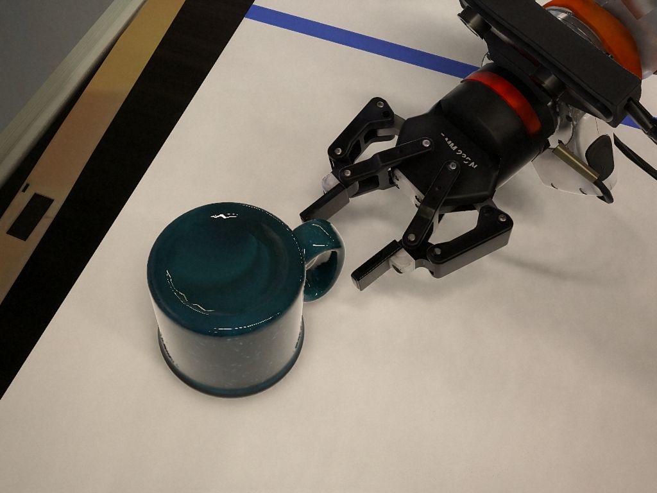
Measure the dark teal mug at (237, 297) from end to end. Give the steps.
Physical span: about 13.0 cm
Edge pixels: (217, 397), (257, 206)
Apparent span = sqrt((257 - 217)^2 + (397 - 206)^2) = 195 px
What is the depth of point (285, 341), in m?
0.405
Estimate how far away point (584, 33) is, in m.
0.424
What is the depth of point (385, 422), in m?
0.434
